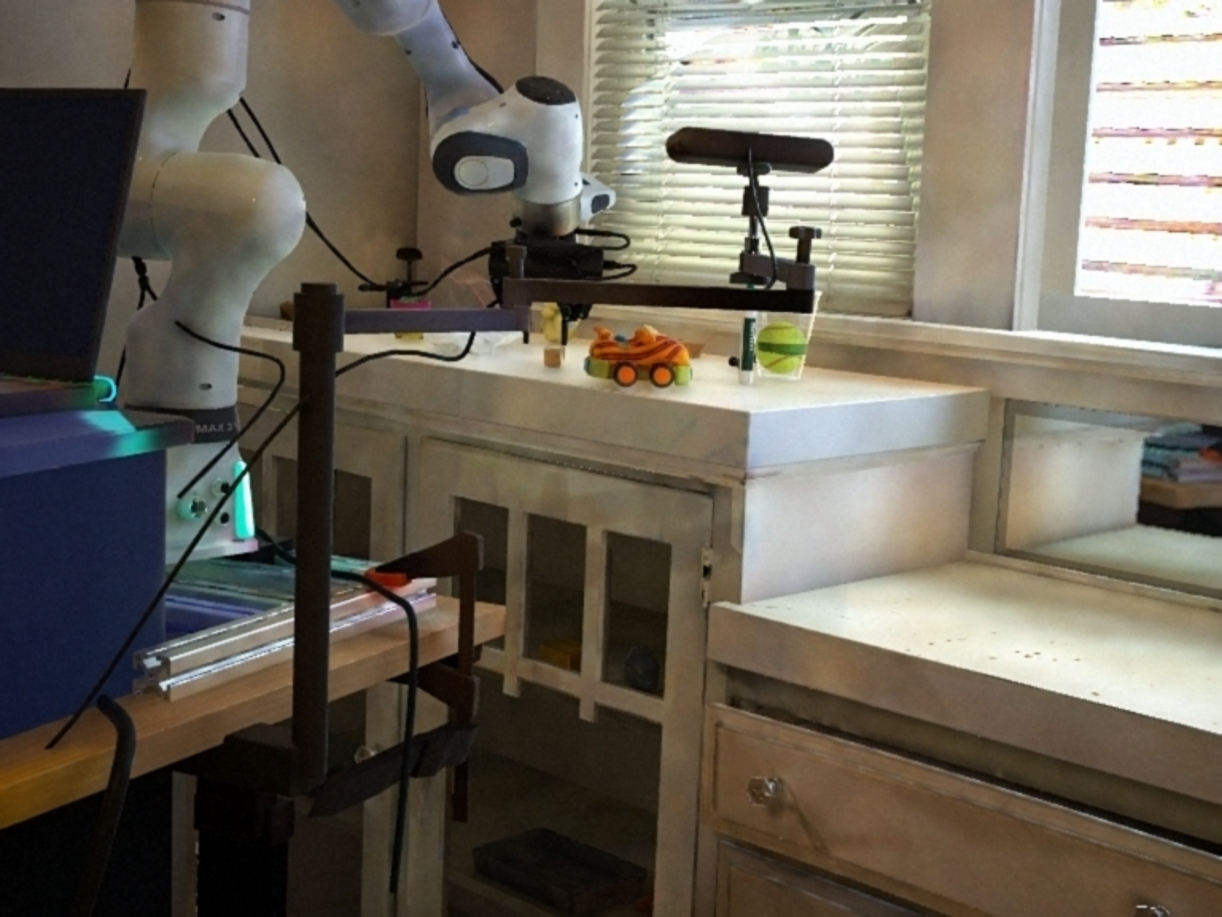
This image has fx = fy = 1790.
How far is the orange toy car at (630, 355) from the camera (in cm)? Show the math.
Physical size ~ 11.7 cm
Endpoints: (588, 353), (688, 358)
Size in pixels = sqrt((688 - 588)**2 + (358 - 353)**2) = 100 px
Distance = focal length * physical size / size in pixels = 1790 * 11.7 / 100 = 209.4 cm
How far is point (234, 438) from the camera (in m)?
1.71
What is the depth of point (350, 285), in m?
2.92
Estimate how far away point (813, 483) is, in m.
2.02
